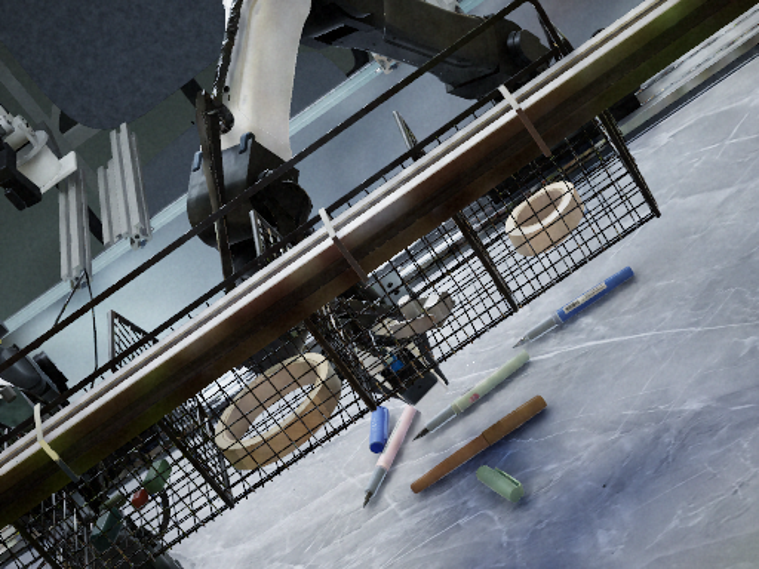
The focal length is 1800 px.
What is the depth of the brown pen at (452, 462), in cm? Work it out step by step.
Real size ≈ 7.5 cm
Opposite edges: (412, 490), (484, 440)
Size in the image = √((484 - 412)² + (490 - 440)²) = 88 px
Depth = focal length × real size / size in the image = 1800 × 7.5 / 88 = 153.4 cm
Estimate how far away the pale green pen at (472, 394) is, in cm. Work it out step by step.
Real size ≈ 12.6 cm
Opposite edges: (412, 440), (527, 353)
Size in the image = √((527 - 412)² + (440 - 353)²) = 144 px
Depth = focal length × real size / size in the image = 1800 × 12.6 / 144 = 157.5 cm
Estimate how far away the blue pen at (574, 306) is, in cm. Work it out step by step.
Real size ≈ 12.4 cm
Opposite edges: (514, 345), (632, 269)
Size in the image = √((632 - 514)² + (345 - 269)²) = 140 px
Depth = focal length × real size / size in the image = 1800 × 12.4 / 140 = 159.4 cm
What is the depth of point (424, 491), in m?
1.517
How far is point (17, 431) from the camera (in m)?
1.062
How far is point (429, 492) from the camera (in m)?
1.512
